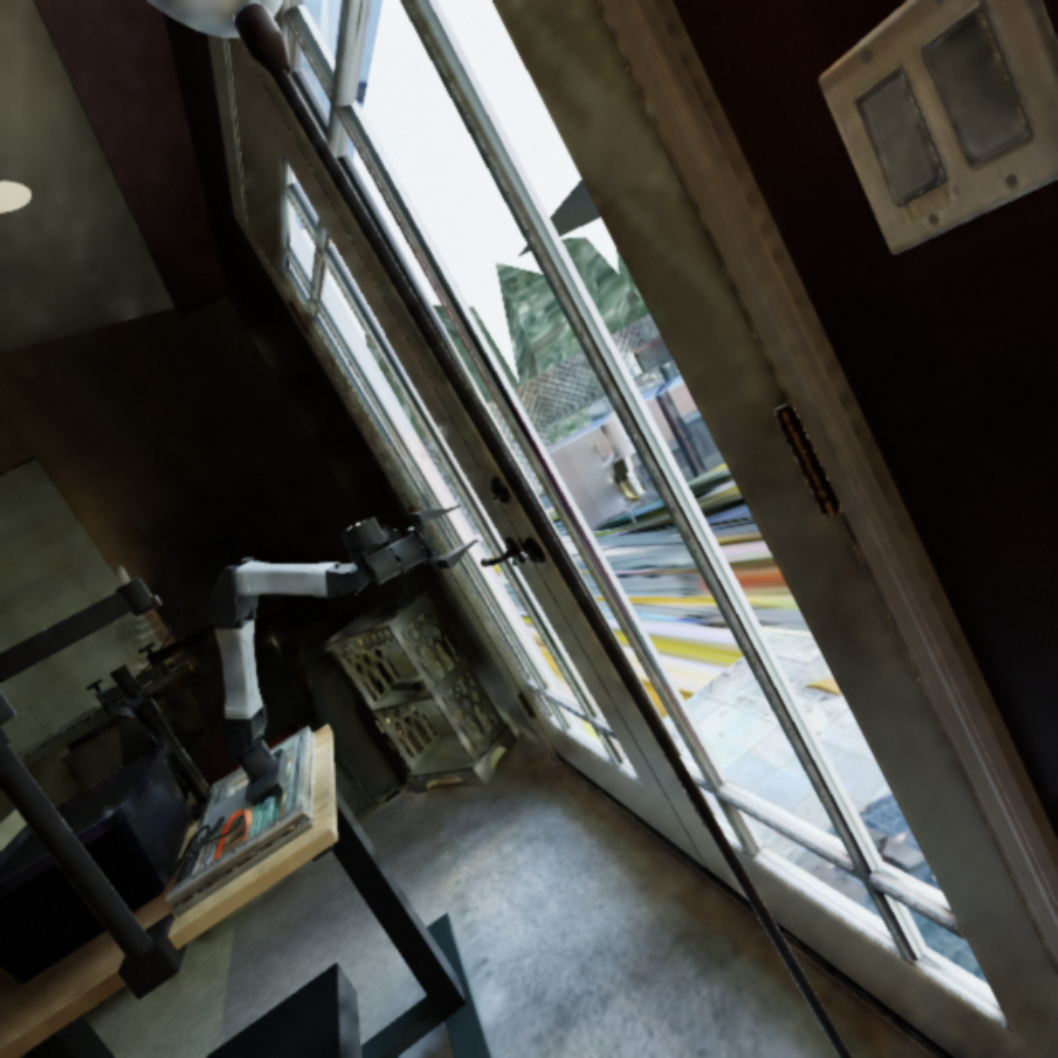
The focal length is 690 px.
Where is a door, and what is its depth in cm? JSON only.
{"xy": [303, 214], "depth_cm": 159.1}
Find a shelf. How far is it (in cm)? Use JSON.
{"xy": [448, 683], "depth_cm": 267.0}
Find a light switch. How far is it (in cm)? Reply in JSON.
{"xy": [913, 151], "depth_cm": 39.1}
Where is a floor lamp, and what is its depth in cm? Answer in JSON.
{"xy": [200, 19], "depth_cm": 75.8}
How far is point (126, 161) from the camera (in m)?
2.106
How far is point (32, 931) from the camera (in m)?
1.243
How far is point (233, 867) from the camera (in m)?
1.216
